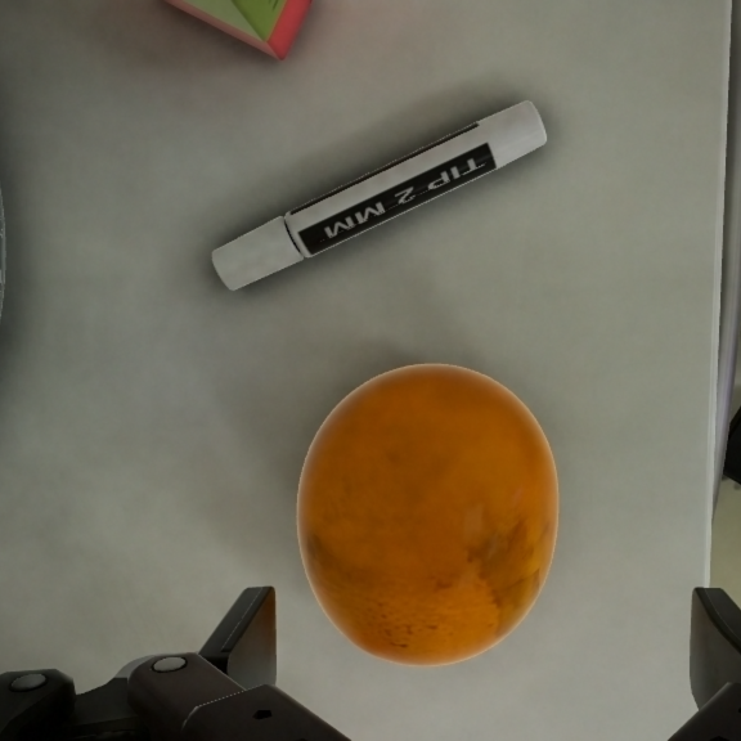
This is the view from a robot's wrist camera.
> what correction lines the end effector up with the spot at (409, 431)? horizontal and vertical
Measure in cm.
left 1.8, then up 3.5
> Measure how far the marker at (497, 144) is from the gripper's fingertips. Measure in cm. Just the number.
15.6
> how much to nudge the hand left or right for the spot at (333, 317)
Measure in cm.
left 4.9
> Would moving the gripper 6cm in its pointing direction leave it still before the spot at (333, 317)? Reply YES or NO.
YES
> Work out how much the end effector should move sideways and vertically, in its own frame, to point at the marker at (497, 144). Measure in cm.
right 0.9, then up 12.3
